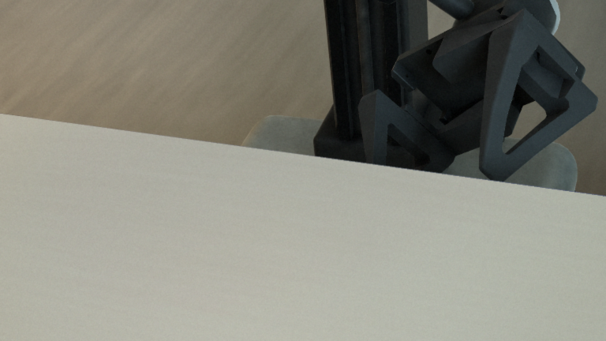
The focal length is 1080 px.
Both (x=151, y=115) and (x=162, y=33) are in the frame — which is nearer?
(x=151, y=115)

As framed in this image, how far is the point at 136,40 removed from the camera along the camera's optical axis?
88.09 inches

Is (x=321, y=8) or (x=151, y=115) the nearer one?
(x=151, y=115)

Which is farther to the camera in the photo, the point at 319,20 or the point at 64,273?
the point at 319,20

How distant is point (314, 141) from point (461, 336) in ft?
3.192

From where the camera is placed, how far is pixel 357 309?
0.419 meters

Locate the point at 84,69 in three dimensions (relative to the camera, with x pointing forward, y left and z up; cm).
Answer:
(215.6, 43.9, 20.2)

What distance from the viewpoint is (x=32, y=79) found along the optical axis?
2145 millimetres

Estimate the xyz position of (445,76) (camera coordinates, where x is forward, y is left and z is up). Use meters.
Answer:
(0.612, -0.081, 0.054)

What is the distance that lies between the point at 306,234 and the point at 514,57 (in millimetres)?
164

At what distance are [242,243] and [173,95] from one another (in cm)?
160.2

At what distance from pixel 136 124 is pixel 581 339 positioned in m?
1.630

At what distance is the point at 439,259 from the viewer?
43.8cm

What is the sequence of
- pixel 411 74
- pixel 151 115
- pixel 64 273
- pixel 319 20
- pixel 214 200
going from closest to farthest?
pixel 64 273 < pixel 214 200 < pixel 411 74 < pixel 151 115 < pixel 319 20

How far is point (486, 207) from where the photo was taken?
0.463 metres

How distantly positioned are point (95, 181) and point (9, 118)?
86 mm

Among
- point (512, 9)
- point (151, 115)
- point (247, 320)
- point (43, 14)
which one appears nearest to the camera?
point (247, 320)

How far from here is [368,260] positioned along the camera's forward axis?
1.451 feet

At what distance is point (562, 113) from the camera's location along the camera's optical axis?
0.563 m

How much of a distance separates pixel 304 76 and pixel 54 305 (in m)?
1.628

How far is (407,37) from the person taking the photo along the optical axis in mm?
1251

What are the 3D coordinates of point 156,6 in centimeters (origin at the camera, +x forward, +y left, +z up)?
(236.1, 32.1, 35.9)

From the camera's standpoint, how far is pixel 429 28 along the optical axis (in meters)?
2.154
